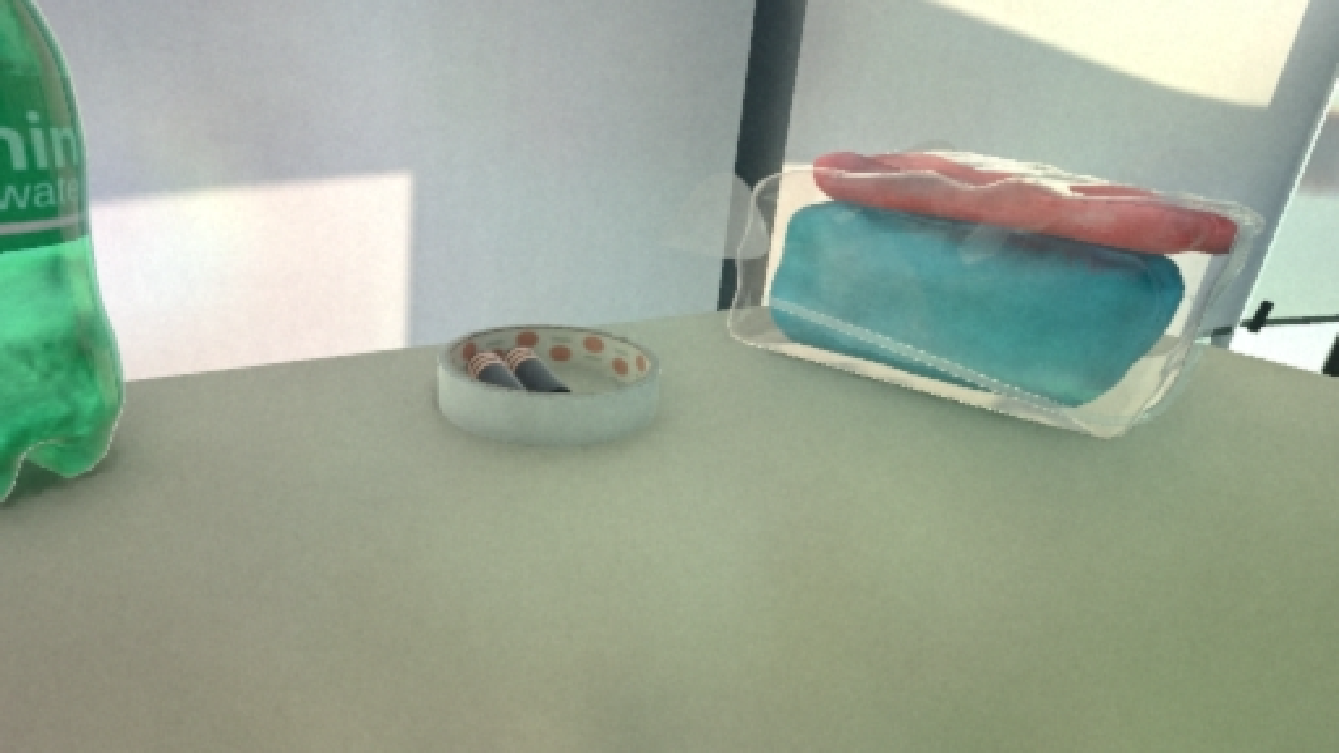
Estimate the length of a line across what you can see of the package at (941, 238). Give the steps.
Physical size ≈ 20.7 cm
Edge pixels: (708, 175), (1218, 314)
Size in the image = √((1218 − 708)² + (314 − 175)²) = 529 px
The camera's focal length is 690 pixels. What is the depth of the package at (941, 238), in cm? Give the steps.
Depth = focal length × physical size / size in the image = 690 × 20.7 / 529 = 27.0 cm
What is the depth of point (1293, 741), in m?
0.144
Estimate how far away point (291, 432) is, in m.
0.228
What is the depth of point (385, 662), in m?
0.140
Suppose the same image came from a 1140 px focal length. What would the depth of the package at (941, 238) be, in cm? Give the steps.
Depth = focal length × physical size / size in the image = 1140 × 20.7 / 529 = 44.6 cm
